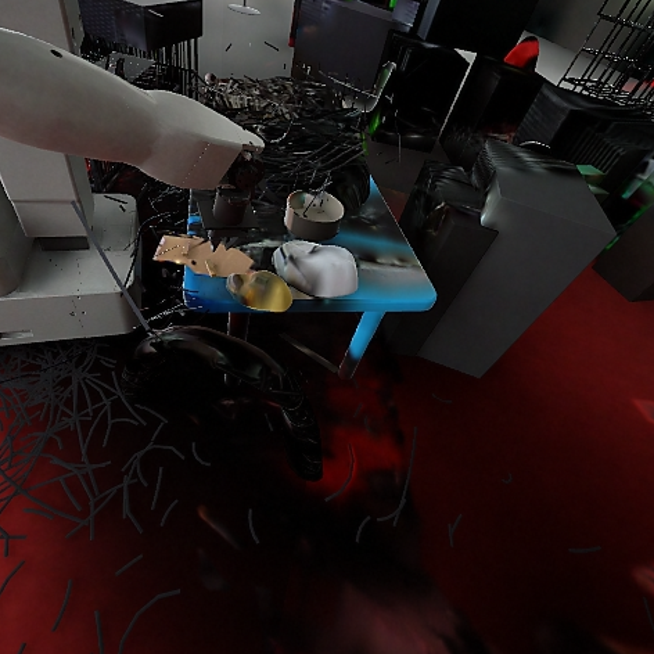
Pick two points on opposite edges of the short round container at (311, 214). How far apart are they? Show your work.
True size ≈ 14.2 cm
Opposite edges: (286, 209), (340, 221)
Size in pixels = sqrt((340 - 286)^2 + (221 - 209)^2) = 55 px
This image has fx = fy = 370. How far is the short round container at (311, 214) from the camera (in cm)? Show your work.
Depth = focal length * true size / size in pixels = 370 * 14.2 / 55 = 95.5 cm
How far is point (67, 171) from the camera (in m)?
0.918
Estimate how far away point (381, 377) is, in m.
1.315
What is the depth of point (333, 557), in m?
0.909
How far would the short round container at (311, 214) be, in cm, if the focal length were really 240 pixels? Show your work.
Depth = focal length * true size / size in pixels = 240 * 14.2 / 55 = 62.0 cm
